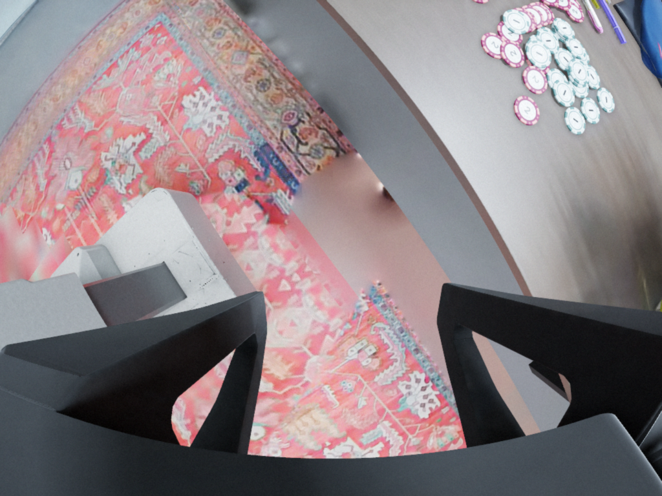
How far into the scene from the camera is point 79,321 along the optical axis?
0.43 metres

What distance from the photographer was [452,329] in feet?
0.28

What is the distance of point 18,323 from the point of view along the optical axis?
310 mm

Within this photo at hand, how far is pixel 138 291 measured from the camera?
66.7 cm

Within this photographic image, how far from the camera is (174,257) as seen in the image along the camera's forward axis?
0.86 m

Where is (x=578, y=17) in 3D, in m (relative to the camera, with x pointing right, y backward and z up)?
(0.382, -0.326, 0.356)

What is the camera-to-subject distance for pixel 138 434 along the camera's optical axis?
31mm

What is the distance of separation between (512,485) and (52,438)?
3.5cm

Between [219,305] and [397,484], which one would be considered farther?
[219,305]

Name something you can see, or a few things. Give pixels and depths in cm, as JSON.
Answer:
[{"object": "white poker chip", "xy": [578, 127], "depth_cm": 34.5}]

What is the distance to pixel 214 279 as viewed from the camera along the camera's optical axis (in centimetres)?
86.1

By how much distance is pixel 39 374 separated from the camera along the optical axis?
0.075 ft

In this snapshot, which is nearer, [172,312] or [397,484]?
[397,484]

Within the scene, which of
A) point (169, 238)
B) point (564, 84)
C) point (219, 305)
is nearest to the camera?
point (219, 305)

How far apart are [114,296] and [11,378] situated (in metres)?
0.70

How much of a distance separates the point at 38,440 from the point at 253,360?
0.226 ft

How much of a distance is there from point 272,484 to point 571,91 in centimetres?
51.5

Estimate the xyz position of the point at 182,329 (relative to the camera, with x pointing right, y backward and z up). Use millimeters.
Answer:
(-23, -47, -12)
